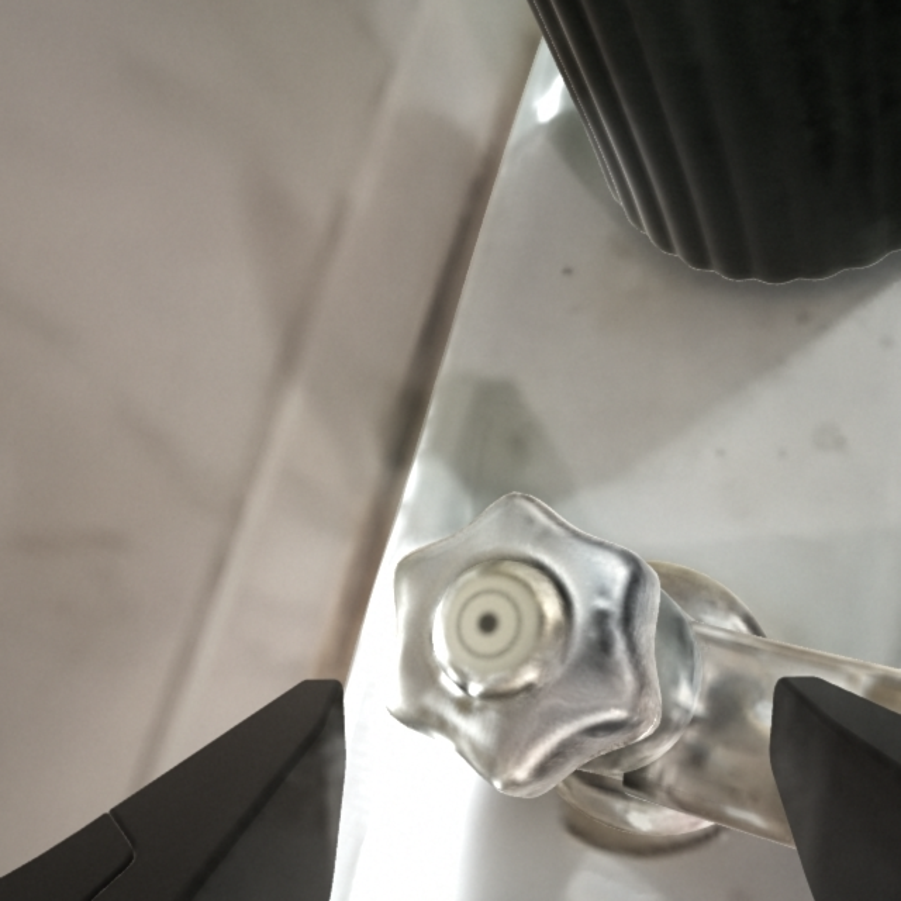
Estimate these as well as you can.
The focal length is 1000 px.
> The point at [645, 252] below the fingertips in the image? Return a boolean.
False.
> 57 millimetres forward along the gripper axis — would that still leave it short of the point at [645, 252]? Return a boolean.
True
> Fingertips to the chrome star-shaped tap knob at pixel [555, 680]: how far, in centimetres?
Approximately 0.6 centimetres.
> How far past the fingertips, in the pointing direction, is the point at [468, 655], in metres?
Approximately 0.007 metres.
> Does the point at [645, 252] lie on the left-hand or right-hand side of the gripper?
Right.
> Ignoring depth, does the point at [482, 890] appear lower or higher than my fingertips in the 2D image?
Lower.
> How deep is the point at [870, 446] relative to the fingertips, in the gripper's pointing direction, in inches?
Approximately 2.8 inches.
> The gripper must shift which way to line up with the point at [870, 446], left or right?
Right.
